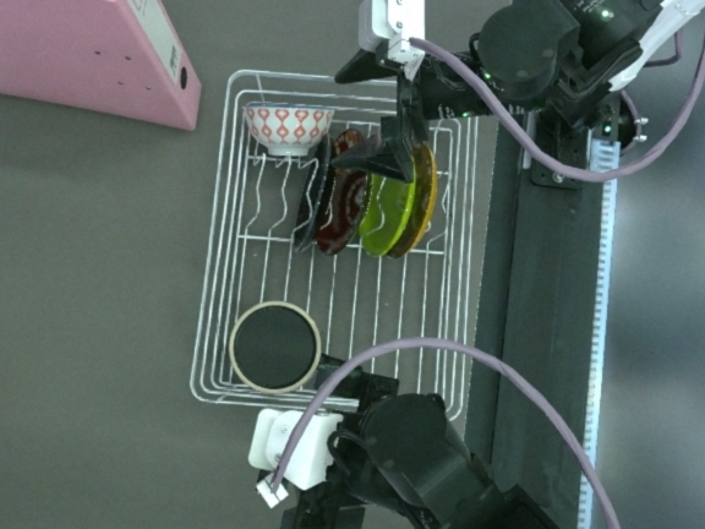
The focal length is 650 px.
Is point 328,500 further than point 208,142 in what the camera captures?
No

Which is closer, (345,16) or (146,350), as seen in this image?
(146,350)

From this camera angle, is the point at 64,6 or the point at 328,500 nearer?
the point at 328,500

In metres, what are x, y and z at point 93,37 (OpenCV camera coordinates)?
(-0.271, -0.237, 0.669)

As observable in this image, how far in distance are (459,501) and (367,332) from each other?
44.4 centimetres

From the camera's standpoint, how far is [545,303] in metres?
0.86

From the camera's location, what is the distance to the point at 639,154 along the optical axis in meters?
0.90

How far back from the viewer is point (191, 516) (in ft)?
2.64

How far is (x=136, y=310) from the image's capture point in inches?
33.51

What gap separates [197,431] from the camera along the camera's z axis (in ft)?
2.70

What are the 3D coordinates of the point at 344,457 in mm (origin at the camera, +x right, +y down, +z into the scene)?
(-6, 151, 508)

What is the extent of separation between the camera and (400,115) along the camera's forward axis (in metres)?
0.53

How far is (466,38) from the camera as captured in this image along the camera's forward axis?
36.62 inches

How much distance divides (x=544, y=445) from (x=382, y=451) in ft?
1.57

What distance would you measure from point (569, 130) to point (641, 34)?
30.8cm

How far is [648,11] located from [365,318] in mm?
481

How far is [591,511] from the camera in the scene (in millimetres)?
844

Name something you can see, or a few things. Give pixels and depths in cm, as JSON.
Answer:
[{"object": "rice bowl", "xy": [266, 125], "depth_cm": 77.9}, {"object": "white wire dish rack", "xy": [231, 77], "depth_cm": 78.9}, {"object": "black mug", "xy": [288, 347], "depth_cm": 71.2}]
